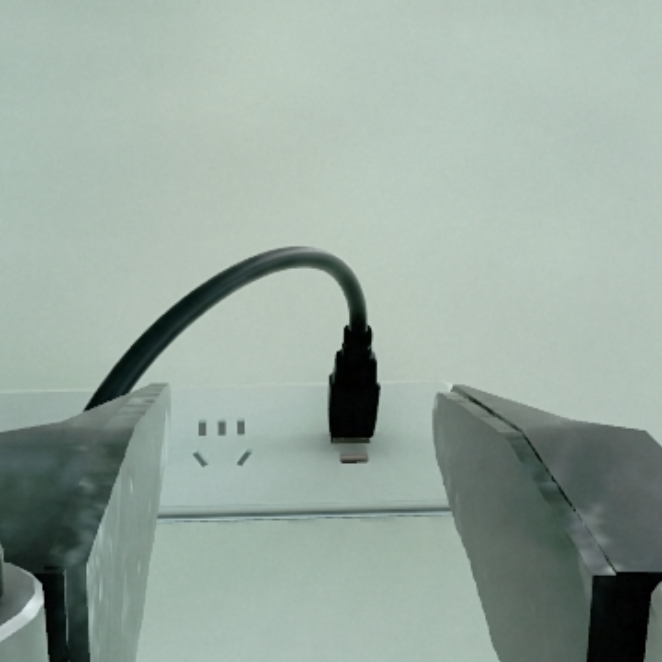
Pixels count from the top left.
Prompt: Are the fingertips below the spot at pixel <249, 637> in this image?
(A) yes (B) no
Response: (B) no

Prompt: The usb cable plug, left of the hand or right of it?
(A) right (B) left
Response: (A) right

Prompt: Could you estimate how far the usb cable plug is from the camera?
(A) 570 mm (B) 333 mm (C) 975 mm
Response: (B) 333 mm

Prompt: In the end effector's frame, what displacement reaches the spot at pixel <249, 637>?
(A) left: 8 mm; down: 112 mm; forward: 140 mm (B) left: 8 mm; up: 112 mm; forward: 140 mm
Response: (A) left: 8 mm; down: 112 mm; forward: 140 mm

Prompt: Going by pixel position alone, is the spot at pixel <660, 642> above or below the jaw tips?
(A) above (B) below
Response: (B) below

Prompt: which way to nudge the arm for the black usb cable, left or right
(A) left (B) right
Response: (B) right

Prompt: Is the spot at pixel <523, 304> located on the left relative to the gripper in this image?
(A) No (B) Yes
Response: (A) No

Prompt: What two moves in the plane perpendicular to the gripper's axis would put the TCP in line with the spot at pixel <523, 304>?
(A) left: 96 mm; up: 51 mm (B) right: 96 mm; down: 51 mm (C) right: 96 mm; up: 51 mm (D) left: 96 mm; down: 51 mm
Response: (B) right: 96 mm; down: 51 mm

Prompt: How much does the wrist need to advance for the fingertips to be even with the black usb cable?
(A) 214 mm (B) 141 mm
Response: (B) 141 mm

